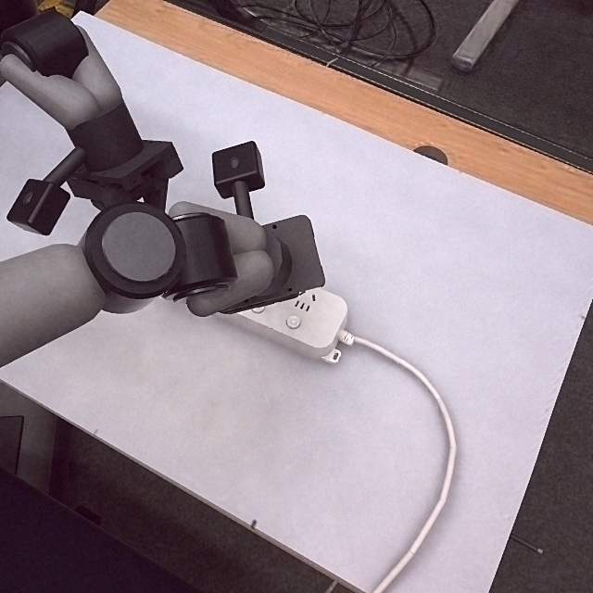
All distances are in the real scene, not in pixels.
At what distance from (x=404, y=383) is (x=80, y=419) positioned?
337mm

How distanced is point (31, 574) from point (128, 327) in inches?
13.52

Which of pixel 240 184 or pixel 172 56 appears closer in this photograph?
pixel 240 184

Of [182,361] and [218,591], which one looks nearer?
[182,361]

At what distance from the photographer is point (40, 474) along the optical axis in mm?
1107

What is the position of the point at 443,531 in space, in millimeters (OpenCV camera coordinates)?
(139, 222, 607)

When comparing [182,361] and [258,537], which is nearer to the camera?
[182,361]

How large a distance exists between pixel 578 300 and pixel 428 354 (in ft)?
0.63

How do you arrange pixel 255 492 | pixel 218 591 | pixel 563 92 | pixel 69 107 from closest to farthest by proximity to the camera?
1. pixel 69 107
2. pixel 255 492
3. pixel 218 591
4. pixel 563 92

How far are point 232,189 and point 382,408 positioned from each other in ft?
0.90

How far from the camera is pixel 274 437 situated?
0.65m

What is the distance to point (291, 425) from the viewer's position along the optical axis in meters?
0.65

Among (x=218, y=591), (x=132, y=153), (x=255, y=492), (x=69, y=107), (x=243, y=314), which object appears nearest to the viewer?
(x=69, y=107)

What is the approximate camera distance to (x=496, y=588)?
47.38 inches

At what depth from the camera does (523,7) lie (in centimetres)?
200.7

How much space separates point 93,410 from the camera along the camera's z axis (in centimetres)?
65.7

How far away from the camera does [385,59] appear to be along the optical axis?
188.0 centimetres

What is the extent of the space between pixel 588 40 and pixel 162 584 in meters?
1.93

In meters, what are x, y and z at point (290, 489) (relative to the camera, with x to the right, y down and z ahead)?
(-0.006, 0.188, 0.623)

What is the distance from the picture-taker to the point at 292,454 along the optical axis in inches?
25.20

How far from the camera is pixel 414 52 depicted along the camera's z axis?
1886 mm

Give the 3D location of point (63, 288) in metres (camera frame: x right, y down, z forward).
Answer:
(-0.136, -0.005, 0.375)

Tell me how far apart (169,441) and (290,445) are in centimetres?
12.2
